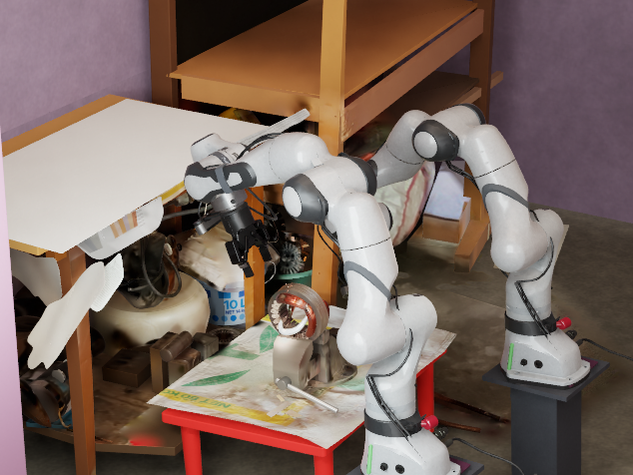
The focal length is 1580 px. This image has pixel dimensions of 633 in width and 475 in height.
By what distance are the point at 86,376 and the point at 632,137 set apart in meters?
2.657

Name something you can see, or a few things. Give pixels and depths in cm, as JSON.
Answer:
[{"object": "dark brown block", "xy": [172, 365], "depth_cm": 410.1}, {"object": "motor stator", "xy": [282, 320], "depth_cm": 388.2}, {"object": "bench vise", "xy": [319, 363], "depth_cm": 393.6}]

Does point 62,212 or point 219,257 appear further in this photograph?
point 219,257

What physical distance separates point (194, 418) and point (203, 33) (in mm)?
1428

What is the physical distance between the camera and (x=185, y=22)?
4681 millimetres

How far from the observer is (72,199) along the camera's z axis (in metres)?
3.787

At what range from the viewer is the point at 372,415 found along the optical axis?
11.240 ft

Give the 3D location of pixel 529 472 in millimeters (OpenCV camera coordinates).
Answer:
(542, 598, 4008)

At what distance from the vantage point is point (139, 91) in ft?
15.337

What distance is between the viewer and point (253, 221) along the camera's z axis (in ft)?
12.555

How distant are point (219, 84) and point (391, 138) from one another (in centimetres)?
77.0

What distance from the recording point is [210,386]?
3.985 meters

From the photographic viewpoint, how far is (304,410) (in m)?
3.834

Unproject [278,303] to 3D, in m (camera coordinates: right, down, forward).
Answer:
(-0.094, 0.163, 3.862)

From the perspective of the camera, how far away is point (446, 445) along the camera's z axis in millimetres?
3476

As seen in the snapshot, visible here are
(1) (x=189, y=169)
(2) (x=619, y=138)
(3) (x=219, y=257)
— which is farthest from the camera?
(2) (x=619, y=138)

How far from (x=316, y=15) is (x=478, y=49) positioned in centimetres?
60.6

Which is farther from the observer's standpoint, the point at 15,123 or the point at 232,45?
the point at 232,45
